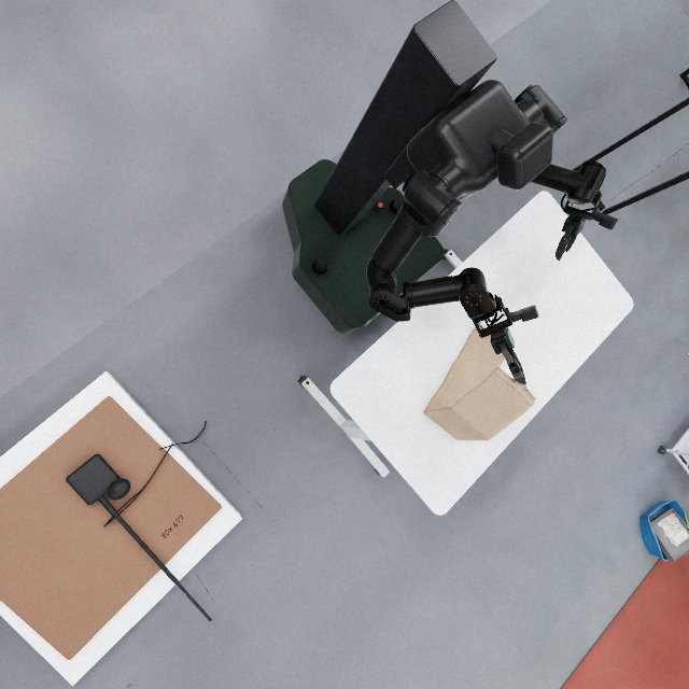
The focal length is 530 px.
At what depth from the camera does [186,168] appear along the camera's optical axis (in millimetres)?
2483

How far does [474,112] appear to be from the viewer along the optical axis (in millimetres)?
1326

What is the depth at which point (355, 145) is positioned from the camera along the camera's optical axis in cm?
174.0

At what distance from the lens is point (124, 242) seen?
2.373m

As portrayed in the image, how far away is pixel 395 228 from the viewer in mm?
1390

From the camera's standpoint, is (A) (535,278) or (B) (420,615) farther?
(B) (420,615)

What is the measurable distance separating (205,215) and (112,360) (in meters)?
0.786

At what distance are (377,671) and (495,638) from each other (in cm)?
64.0

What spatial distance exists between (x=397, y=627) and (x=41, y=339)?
6.882 ft

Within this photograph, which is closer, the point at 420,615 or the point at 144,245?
the point at 144,245

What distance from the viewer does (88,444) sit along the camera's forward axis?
2.155 m

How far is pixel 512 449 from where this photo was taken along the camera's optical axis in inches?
110.33

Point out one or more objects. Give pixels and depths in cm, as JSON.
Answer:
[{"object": "blue bin", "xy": [648, 533], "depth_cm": 292.4}, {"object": "black square-ended rod", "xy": [101, 477], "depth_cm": 211.0}, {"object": "long brown towel", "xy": [479, 379], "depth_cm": 189.9}, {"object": "brown board", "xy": [46, 550], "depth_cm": 207.5}, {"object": "white slab", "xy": [23, 455], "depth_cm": 209.5}]

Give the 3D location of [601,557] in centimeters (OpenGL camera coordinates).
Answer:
(140.9, -116.6, -288.3)

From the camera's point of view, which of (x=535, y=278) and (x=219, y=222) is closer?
(x=535, y=278)

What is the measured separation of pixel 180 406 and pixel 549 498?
1982mm

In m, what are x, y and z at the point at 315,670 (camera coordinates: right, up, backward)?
(-0.131, -1.493, -2.410)

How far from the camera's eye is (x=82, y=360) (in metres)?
2.276
